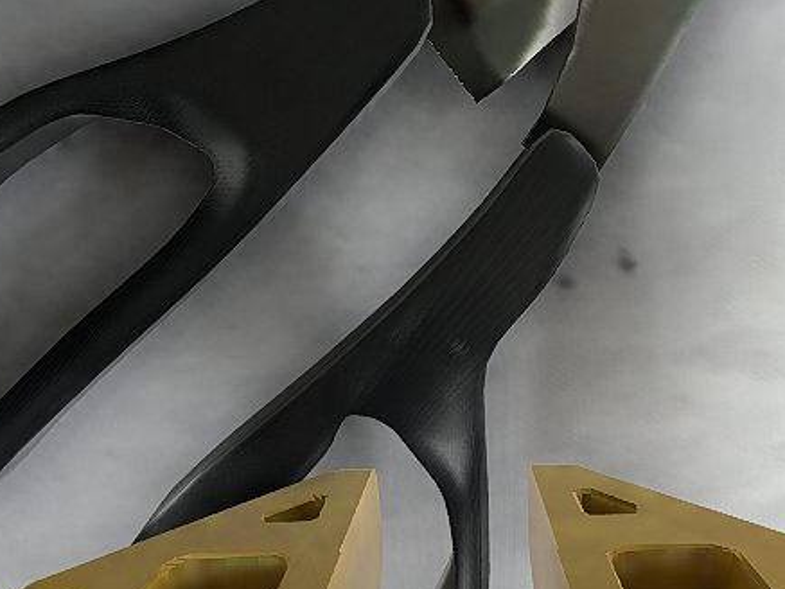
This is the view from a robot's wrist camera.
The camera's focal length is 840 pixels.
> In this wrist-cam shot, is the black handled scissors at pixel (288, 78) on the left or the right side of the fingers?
left
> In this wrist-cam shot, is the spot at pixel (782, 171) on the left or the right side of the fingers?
right
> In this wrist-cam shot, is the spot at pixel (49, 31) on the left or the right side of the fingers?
left
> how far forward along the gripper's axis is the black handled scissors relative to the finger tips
0.011 m
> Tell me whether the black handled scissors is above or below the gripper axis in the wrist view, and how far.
0.046 m up
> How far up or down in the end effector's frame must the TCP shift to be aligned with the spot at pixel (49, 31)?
0.048 m up
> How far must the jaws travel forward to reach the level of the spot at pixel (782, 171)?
0.018 m
